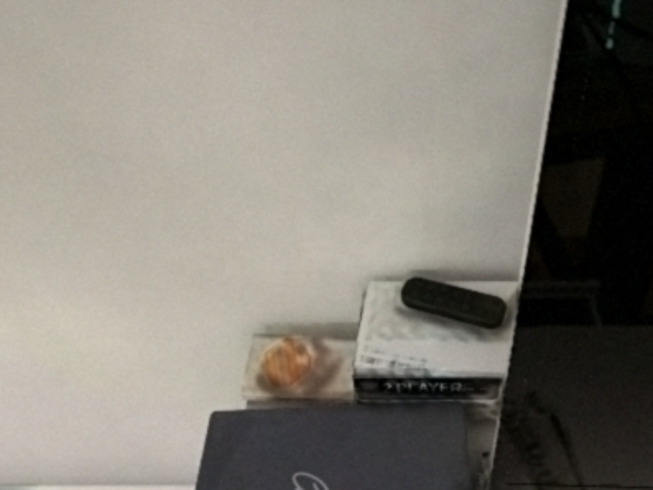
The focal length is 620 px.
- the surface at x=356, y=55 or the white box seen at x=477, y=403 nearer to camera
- The surface at x=356, y=55
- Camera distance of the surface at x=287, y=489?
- 58.2 centimetres
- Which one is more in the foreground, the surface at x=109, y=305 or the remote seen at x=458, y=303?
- The remote seen at x=458, y=303
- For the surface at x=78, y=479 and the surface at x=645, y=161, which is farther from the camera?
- The surface at x=78, y=479
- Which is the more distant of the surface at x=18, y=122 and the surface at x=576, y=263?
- The surface at x=18, y=122
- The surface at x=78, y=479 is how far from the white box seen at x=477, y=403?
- 87.2 centimetres
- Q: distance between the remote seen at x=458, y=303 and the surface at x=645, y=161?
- 35.5 centimetres
